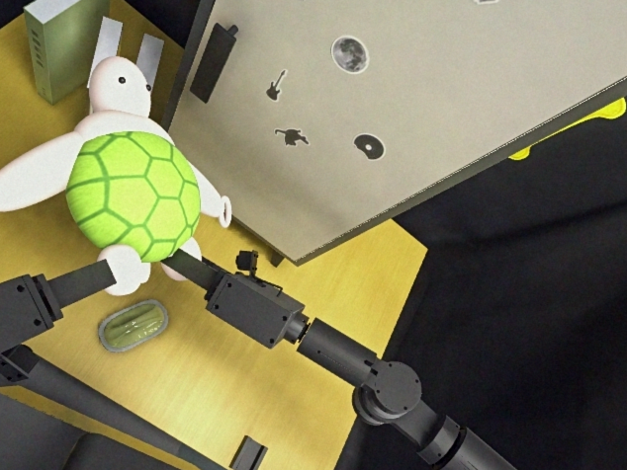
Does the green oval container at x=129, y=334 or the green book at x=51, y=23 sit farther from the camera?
the green oval container

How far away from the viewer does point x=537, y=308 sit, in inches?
~53.9 in

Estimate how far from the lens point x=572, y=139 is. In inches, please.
~43.4 in

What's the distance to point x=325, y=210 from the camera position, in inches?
~31.3 in

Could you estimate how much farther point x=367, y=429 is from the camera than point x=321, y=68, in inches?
~51.6 in

